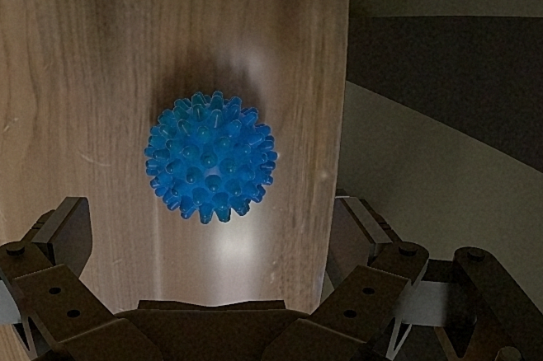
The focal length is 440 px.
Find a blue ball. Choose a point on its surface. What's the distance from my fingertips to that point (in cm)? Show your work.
Where the fingertips would meet: pixel (211, 217), depth ≈ 15.4 cm
Blue ball: pixel (186, 161), depth ≈ 19.8 cm
Forward = object depth − fingertip depth = 19.8 − 15.4 = 4.4 cm
Right of the fingertips ≈ -1.2 cm
Down from the fingertips ≈ -1.7 cm
Distance = √(forward² + right² + down²) = √(4.4² + (-1.2)² + (-1.7)²) = 4.9 cm
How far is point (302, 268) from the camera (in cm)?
27.6
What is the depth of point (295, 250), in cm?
27.2
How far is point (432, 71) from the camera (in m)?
0.539
